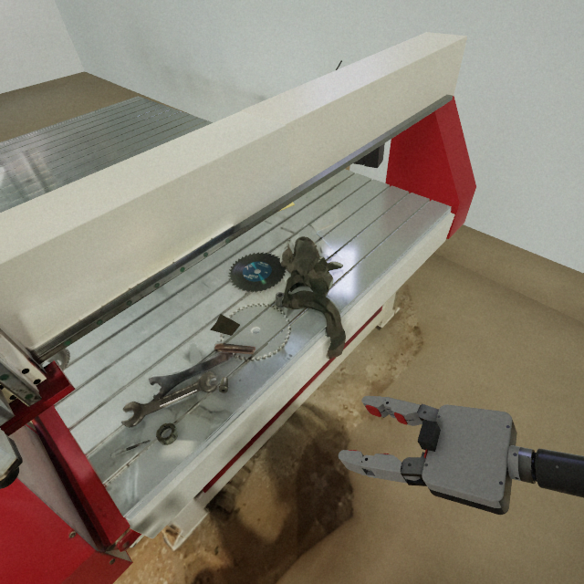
By my estimate, the dark olive cloth @ (306, 261) is 43.6 inches from the camera.
The estimated distance from the dark flat wrench @ (170, 383) to the dark olive cloth @ (306, 261) is 20.5 inches.
The camera's distance to the blue black saw blade @ (269, 272) comes out to 45.4 inches.
From the viewpoint of this photo, the open-end wrench @ (140, 414) is 32.9 inches away.
The spot at (506, 455) sits 20.6 inches from the camera.
